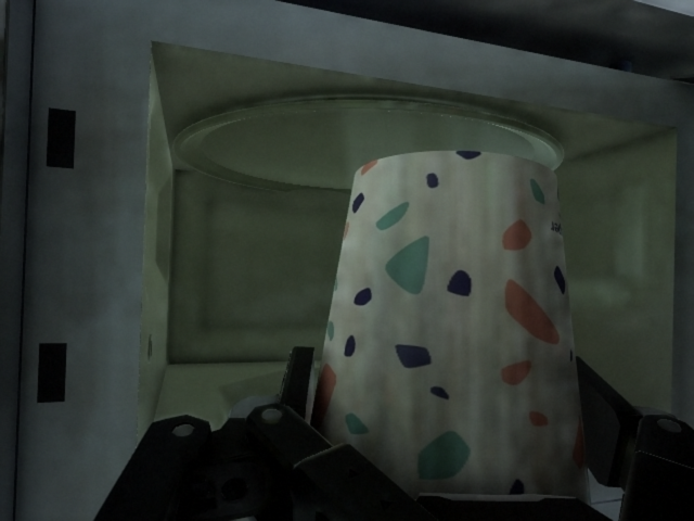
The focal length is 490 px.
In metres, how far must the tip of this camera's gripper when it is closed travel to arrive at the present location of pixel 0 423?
0.156

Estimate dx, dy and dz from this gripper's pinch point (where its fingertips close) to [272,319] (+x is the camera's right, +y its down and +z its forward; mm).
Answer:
(-109, 29, 370)

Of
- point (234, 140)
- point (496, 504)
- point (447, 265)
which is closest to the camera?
point (496, 504)

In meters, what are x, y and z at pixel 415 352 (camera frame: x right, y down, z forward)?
(0.016, 0.021, 0.113)

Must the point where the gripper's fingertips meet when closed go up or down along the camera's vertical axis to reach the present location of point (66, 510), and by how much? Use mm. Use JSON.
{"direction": "down", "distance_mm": 67}

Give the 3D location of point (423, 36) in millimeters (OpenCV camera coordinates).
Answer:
(39, -115, 251)

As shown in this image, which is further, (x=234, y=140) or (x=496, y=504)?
(x=234, y=140)

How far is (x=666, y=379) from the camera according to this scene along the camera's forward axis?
0.306 metres

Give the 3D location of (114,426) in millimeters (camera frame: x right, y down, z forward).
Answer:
(-98, 70, 206)

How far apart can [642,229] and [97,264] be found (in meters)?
0.328

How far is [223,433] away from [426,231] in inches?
2.64

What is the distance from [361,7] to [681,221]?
23.5cm

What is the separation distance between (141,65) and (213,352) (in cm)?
33.8

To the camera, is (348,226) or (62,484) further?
(62,484)

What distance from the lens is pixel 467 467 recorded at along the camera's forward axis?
0.106 m

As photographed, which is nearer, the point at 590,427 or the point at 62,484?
the point at 590,427

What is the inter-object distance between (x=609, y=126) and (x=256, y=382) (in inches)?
13.16

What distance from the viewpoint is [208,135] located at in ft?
1.110

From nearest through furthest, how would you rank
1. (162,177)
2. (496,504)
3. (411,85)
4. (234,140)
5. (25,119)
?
(496,504)
(25,119)
(411,85)
(234,140)
(162,177)

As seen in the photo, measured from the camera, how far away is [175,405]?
1.109 feet

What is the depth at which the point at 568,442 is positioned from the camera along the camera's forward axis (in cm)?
11.5

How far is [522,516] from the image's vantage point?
8.9 centimetres

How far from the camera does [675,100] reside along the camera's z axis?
305 millimetres

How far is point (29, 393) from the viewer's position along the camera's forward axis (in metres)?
0.197

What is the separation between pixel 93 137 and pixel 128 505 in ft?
0.552

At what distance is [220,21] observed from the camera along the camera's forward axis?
0.220 m

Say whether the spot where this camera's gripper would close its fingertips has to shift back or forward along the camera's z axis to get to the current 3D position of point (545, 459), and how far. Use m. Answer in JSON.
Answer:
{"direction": "back", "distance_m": 0.058}
